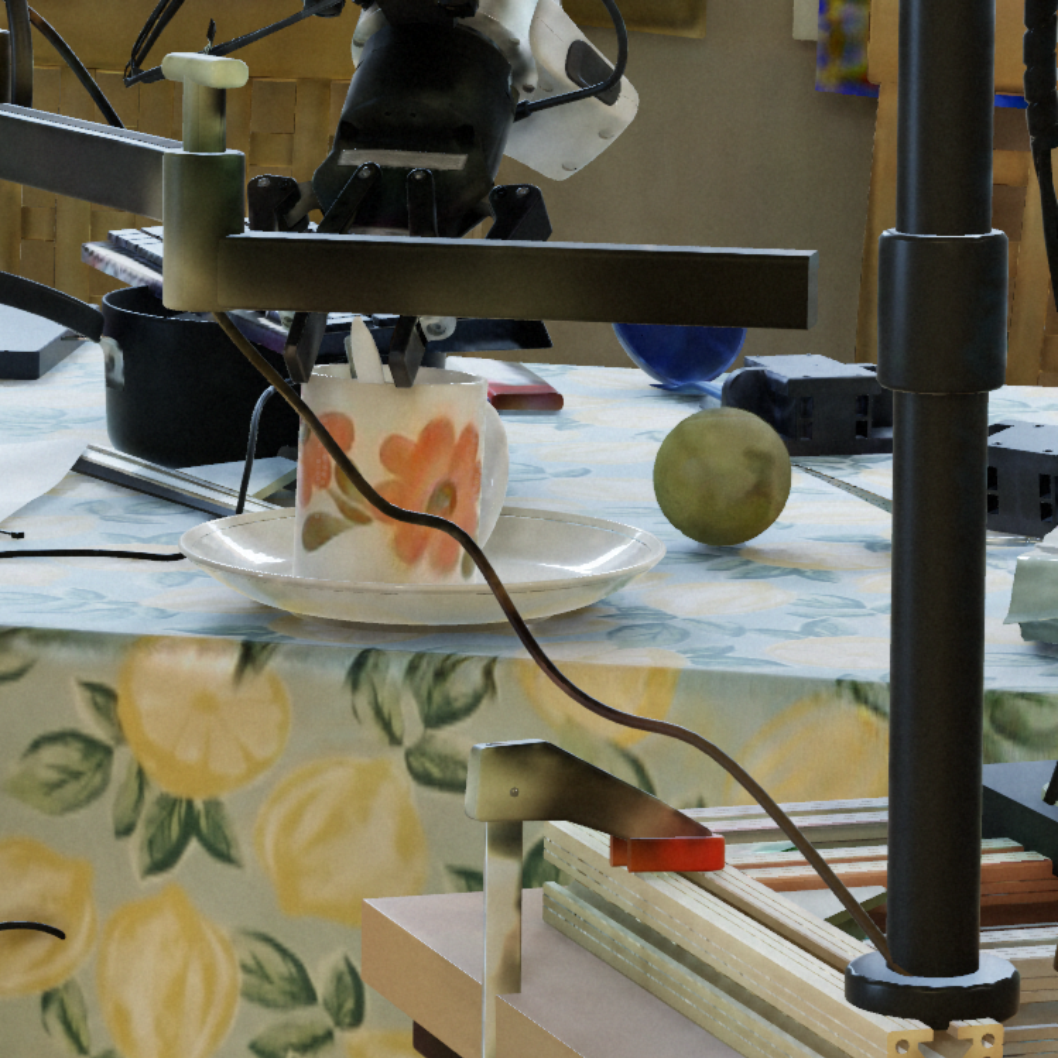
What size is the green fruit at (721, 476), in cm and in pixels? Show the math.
Physical size ≈ 6.8 cm
Edge pixels: (651, 476), (793, 476)
Apparent size = 793 − 651 = 142 px
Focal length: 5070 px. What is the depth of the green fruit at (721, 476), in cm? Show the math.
Depth = focal length × physical size ÷ apparent size = 5070 × 6.8 ÷ 142 = 242.8 cm
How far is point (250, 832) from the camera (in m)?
2.213
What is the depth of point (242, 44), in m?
2.220
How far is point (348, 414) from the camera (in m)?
2.220
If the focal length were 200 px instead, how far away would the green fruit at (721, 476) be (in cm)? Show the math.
Depth = focal length × physical size ÷ apparent size = 200 × 6.8 ÷ 142 = 9.6 cm
